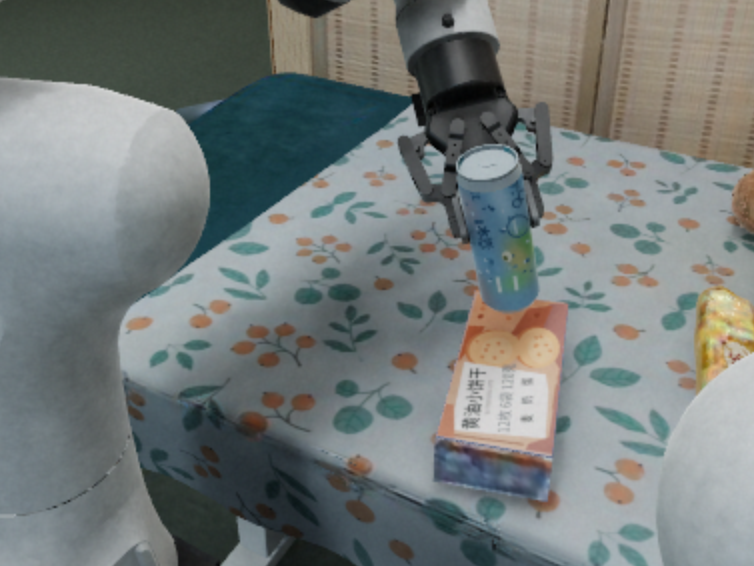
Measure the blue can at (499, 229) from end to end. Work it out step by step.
Real size ≈ 15.1 cm
Opposite edges: (483, 146), (516, 311)
Size in the image = sqrt((516 - 483)^2 + (311 - 146)^2) = 168 px
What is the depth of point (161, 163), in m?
0.41
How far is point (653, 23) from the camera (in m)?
1.32
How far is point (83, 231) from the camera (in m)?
0.39
